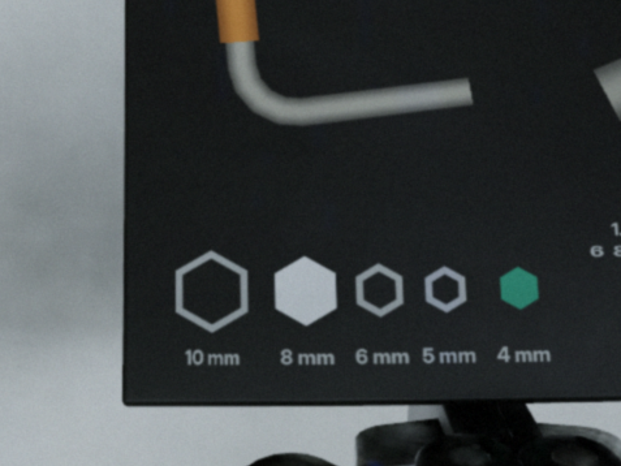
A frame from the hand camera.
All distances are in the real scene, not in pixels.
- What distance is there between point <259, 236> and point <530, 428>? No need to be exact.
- Roughly 4 centimeters.
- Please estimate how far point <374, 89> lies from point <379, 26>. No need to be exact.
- Just about 1 centimeter.
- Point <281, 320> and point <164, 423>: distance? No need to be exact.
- The distance is about 17 centimeters.
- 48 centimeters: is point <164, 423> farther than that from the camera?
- no
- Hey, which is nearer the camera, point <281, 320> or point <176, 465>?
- Point <281, 320> is closest.
